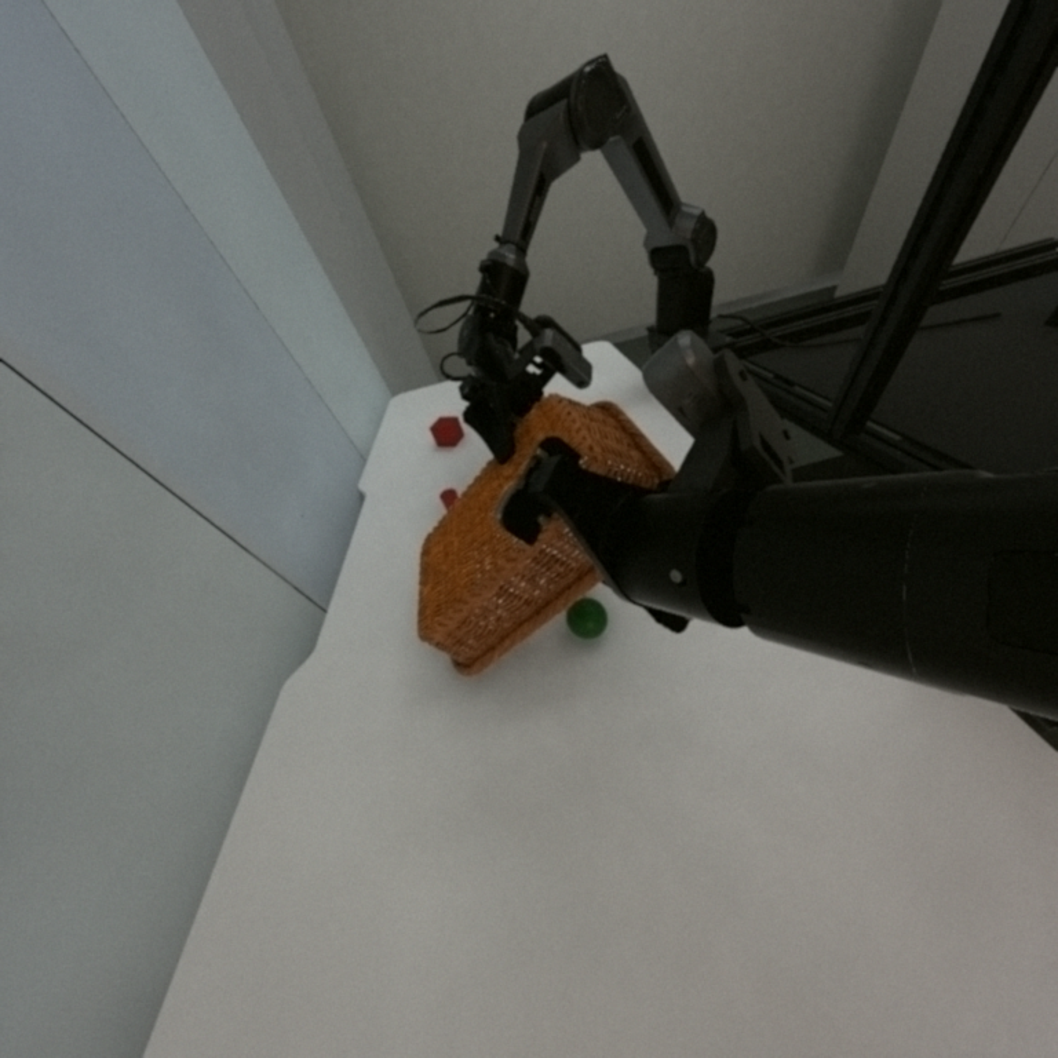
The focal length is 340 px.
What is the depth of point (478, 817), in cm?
27.9
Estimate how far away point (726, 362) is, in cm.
14.7
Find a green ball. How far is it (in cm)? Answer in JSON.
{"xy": [587, 616], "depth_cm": 33.9}
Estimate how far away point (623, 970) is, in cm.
21.2
